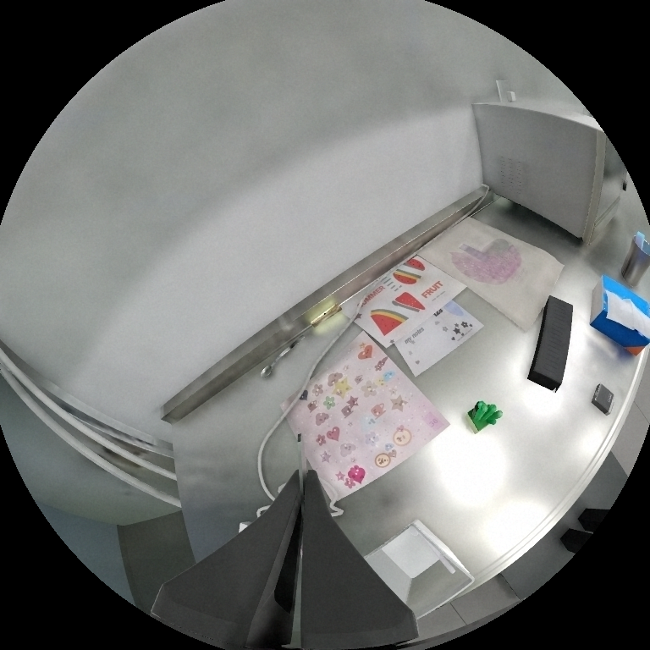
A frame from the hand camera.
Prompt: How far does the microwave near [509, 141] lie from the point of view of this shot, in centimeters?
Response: 31.0

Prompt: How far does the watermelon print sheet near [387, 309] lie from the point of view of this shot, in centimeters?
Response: 43.7

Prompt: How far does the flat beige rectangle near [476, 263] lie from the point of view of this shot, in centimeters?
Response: 40.9

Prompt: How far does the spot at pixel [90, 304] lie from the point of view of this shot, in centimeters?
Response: 28.1

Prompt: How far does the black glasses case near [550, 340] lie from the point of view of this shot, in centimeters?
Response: 23.4

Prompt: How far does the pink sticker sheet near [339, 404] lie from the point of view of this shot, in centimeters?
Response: 36.5

